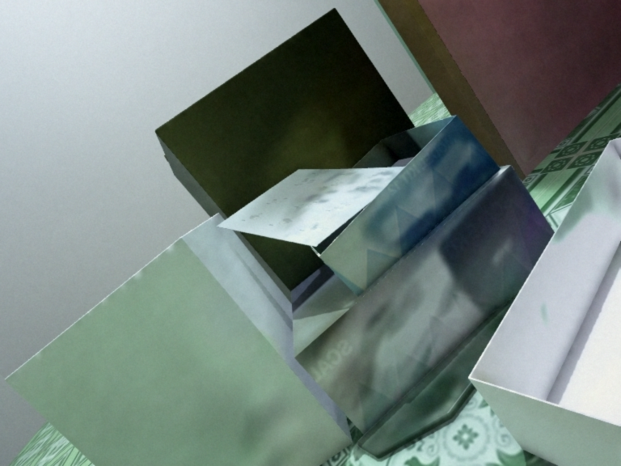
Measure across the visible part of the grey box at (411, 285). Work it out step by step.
Actual size ≈ 30.4 cm
Opposite edges: (312, 376), (523, 185)
Size in pixels = √((523 - 312)² + (376 - 185)²) = 285 px
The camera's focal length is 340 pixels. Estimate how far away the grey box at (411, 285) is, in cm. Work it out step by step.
Distance from the camera = focal length × actual size / size in pixels = 340 × 30.4 / 285 = 36.3 cm
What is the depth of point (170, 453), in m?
0.351
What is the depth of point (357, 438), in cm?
35.8
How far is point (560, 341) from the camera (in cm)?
28.2
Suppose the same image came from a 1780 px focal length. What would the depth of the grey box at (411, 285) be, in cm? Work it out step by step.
Distance from the camera = focal length × actual size / size in pixels = 1780 × 30.4 / 285 = 189.9 cm
